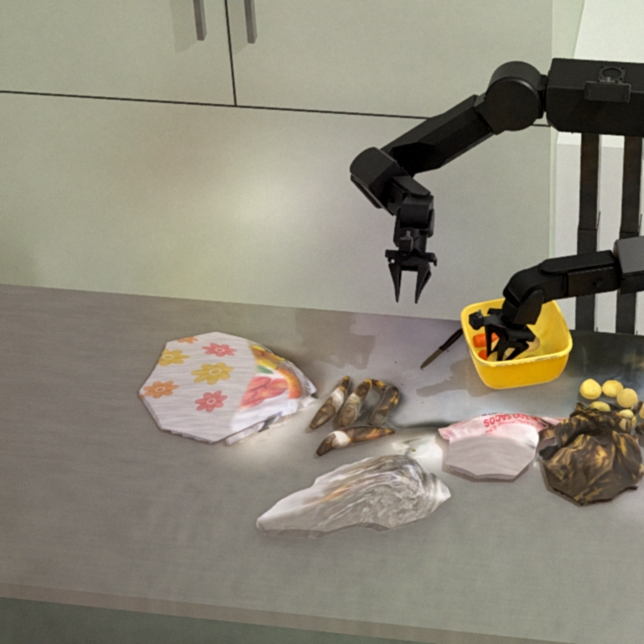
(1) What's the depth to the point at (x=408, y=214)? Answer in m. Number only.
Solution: 4.49
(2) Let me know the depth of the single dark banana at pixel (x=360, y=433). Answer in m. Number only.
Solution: 4.40
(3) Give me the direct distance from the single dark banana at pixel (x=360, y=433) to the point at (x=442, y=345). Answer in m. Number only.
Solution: 0.34
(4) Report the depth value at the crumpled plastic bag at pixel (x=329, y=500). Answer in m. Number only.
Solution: 4.23
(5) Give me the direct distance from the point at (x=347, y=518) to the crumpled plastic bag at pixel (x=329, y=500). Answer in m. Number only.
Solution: 0.07
